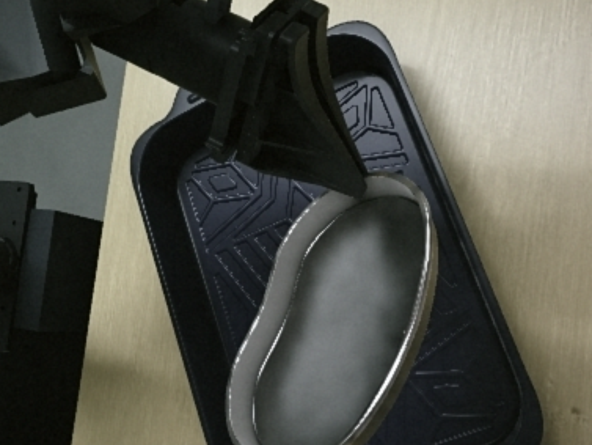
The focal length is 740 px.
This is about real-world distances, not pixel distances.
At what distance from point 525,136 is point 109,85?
1304 mm

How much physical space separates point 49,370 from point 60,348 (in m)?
0.037

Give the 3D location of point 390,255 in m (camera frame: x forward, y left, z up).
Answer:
(0.461, -0.058, -0.020)

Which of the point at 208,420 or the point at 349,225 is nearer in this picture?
the point at 349,225

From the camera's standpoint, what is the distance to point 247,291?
0.722 meters

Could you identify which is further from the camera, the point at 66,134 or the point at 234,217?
the point at 66,134

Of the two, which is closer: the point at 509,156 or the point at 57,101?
the point at 57,101

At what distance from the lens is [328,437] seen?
0.417 meters

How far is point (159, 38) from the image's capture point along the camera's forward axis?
0.453 m

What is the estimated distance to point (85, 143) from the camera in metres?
1.754

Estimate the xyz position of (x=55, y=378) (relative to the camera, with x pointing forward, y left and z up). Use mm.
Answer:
(1060, 355, -230)

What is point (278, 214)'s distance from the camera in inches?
28.39

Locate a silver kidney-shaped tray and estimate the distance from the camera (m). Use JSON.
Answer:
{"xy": [310, 335], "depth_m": 0.469}

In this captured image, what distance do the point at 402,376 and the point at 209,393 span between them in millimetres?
315

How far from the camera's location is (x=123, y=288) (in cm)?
77.7

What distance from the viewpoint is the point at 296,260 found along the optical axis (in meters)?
0.509

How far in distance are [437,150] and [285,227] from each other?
0.159m

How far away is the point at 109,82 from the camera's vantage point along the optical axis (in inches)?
69.00
